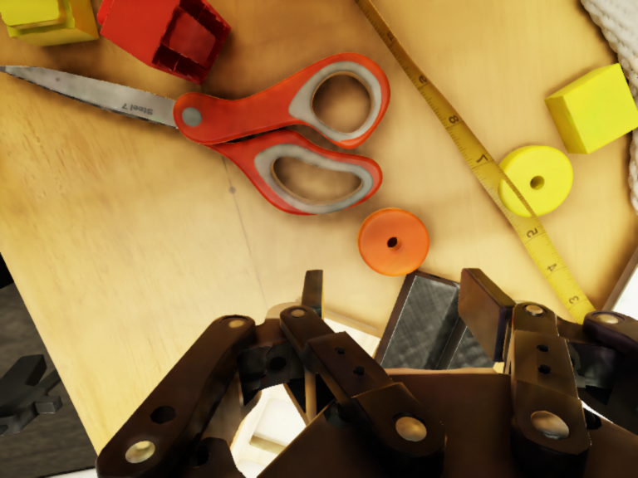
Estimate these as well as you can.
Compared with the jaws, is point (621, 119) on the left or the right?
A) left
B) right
B
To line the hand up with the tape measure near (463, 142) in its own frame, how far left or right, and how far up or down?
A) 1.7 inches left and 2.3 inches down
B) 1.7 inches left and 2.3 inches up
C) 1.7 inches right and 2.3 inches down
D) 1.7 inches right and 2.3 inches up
D
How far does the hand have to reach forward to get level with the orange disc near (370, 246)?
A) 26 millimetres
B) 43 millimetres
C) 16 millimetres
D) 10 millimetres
B
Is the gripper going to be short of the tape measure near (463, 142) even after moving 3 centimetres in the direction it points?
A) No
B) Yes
B
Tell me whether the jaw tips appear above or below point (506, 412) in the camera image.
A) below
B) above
B
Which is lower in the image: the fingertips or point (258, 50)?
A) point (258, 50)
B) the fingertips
B
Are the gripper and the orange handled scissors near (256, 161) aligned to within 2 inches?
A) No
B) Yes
A
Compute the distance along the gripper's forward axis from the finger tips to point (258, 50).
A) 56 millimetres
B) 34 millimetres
A
